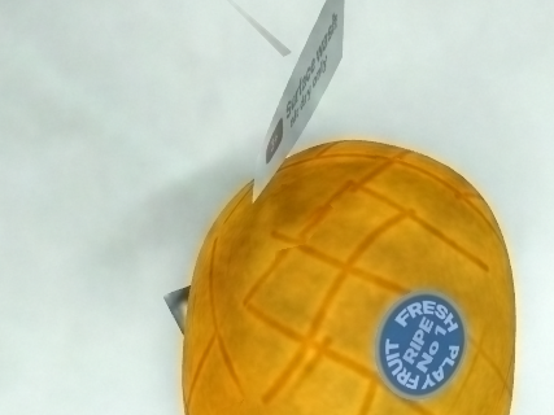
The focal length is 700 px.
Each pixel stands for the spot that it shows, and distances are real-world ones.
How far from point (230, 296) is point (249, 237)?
13 mm

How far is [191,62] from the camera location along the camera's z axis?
23.0cm

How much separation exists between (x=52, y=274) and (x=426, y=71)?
13.4cm

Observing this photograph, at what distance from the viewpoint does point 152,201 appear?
222 millimetres

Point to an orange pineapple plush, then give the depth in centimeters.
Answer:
(345,330), 13.2 centimeters

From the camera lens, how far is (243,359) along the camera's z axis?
138mm

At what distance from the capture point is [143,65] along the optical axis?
22.9 centimetres

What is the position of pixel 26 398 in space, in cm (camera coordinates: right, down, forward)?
(-7.7, 5.9, 21.0)

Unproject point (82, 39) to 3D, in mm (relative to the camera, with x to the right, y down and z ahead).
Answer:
(-61, -51, 231)

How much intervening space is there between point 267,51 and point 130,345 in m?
0.102

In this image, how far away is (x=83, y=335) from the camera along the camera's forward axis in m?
0.214

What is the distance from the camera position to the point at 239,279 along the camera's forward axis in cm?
14.5

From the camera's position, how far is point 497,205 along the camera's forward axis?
222 millimetres

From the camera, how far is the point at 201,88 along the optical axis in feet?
0.748

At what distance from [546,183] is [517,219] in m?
0.015
